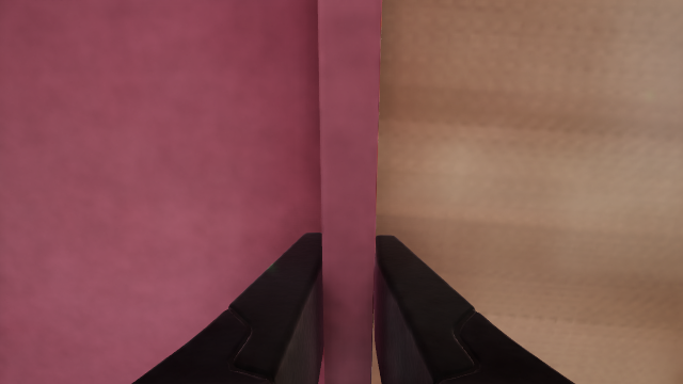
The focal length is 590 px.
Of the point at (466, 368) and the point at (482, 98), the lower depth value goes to the point at (466, 368).
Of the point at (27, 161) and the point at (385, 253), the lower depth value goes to the point at (385, 253).
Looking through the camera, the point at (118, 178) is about 5 inches away.
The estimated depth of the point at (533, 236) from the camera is 5 inches.
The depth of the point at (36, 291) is 5 inches.
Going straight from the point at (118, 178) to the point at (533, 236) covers 4 inches.
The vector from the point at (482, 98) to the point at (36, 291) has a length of 4 inches.
